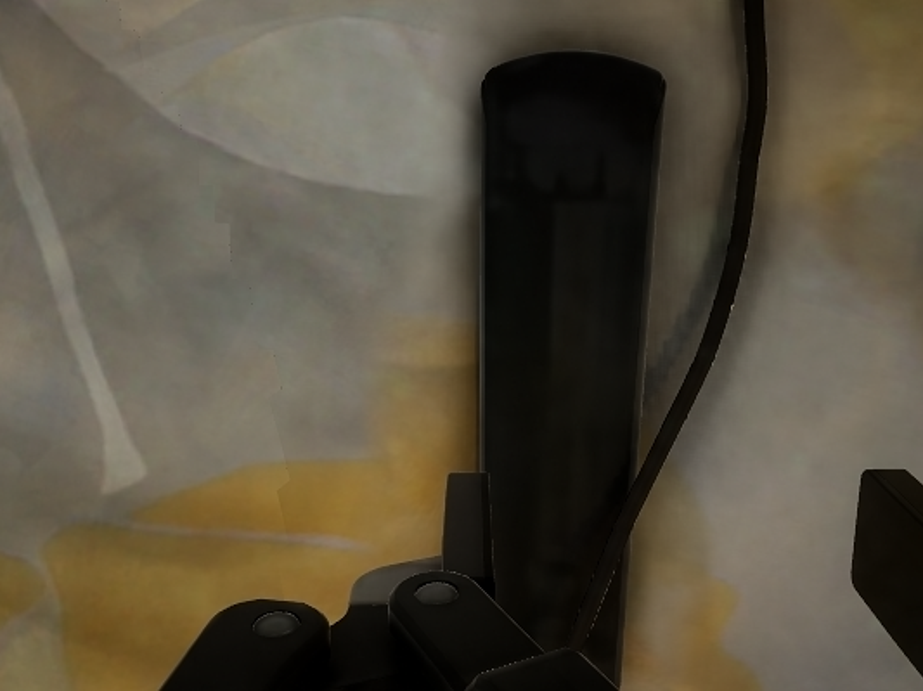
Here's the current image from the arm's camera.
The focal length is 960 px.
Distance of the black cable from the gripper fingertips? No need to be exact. Right now, the black cable is 14 centimetres from the gripper tips.
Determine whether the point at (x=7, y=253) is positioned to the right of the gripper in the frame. No.
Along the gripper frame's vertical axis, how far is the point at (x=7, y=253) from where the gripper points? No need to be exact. The up/down move of the end effector in its own frame that lines it up with the point at (x=7, y=253) is 3 centimetres up.
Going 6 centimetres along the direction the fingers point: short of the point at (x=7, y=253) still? Yes.
